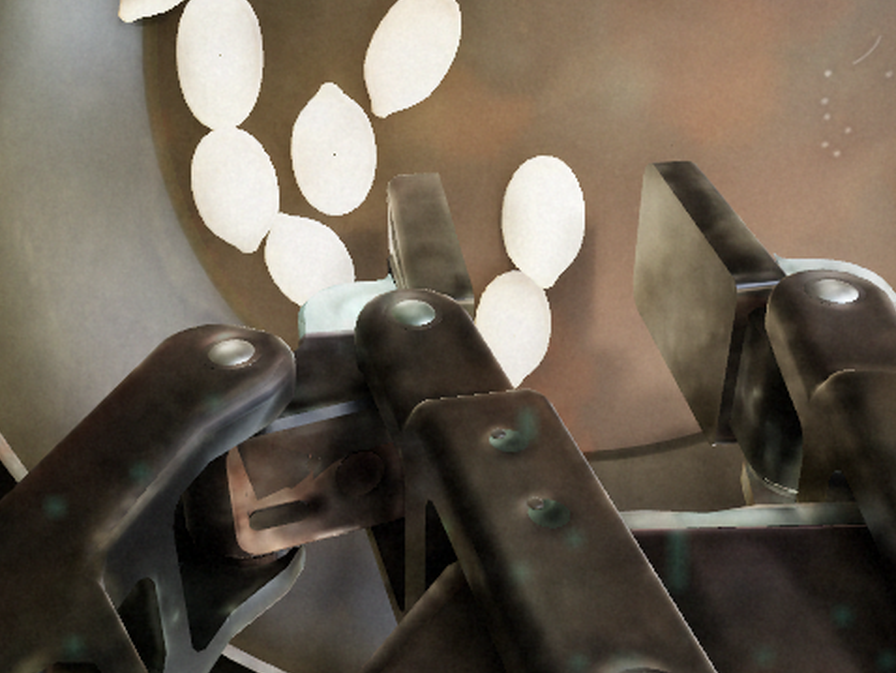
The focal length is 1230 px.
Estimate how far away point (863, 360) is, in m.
0.112
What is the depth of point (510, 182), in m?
0.193
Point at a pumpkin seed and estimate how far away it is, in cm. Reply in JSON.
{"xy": [538, 220], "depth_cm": 19.4}
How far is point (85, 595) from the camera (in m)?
0.089
